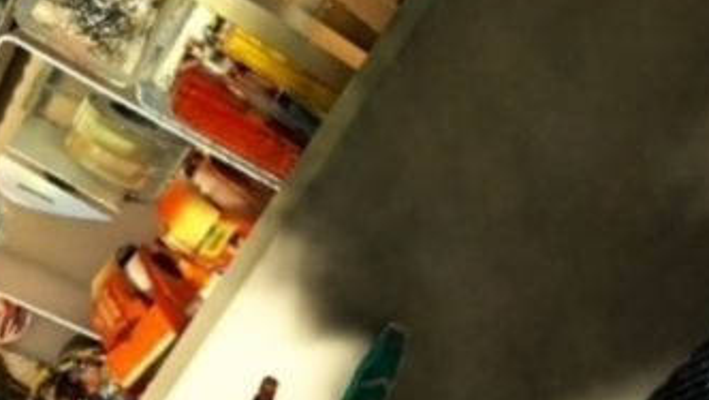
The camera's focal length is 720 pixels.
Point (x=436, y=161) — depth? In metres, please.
Around 0.286 m.
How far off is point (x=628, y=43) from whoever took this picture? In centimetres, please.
About 28.3 cm from the camera.
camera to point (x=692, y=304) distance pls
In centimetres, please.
Point (x=692, y=304) sits about 33.7 cm away.
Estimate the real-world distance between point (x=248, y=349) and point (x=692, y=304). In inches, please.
Approximately 7.8 in.
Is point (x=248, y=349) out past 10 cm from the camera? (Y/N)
Y
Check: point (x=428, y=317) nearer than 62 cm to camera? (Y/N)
Y
